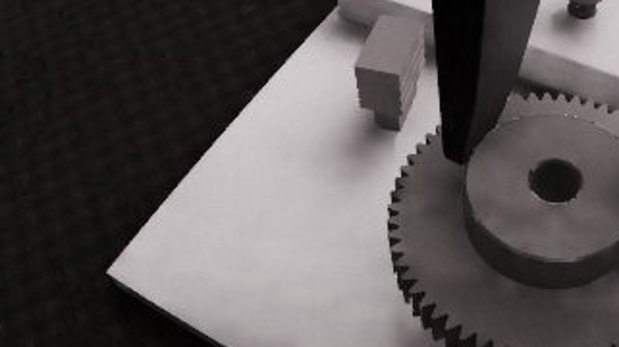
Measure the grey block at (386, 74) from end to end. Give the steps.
Physical size: about 2.9 cm
Endpoints: (374, 116), (403, 17)
Size in pixels = sqrt((403 - 374)^2 + (116 - 17)^2) = 103 px
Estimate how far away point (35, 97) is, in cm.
23.6
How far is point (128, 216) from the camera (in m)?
0.204
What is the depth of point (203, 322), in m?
0.175
